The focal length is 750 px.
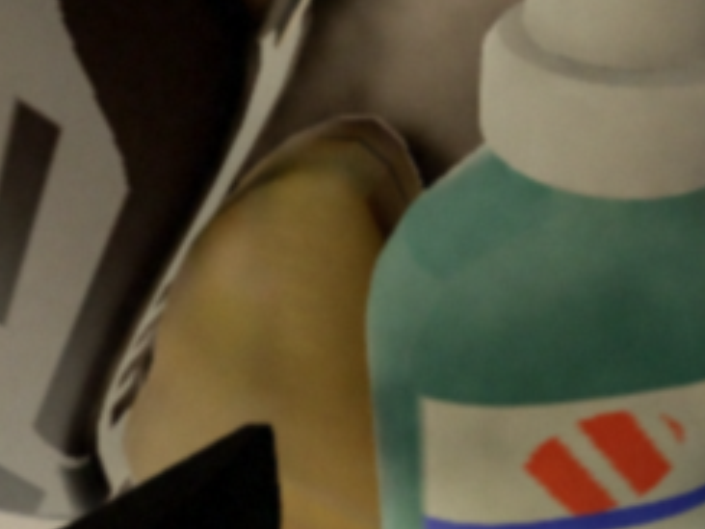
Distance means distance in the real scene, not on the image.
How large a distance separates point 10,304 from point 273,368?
0.033 meters

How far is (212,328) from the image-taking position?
96mm

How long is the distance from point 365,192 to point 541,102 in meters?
0.029

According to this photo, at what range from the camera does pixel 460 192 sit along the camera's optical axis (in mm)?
62

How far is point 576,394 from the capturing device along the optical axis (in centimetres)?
6.2

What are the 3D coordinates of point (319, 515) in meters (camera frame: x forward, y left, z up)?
(0.115, 0.005, -0.038)

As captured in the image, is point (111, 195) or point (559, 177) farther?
point (111, 195)

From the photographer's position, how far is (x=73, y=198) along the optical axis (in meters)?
0.083

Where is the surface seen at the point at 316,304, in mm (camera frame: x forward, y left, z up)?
(87, 4, -5)

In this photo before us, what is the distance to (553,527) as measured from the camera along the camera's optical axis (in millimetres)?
75

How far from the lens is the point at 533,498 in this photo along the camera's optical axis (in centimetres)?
7.2

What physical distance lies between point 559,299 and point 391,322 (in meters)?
0.015

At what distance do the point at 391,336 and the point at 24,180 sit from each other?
4.5 centimetres

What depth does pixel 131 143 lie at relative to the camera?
75mm

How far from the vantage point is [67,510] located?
13.3cm
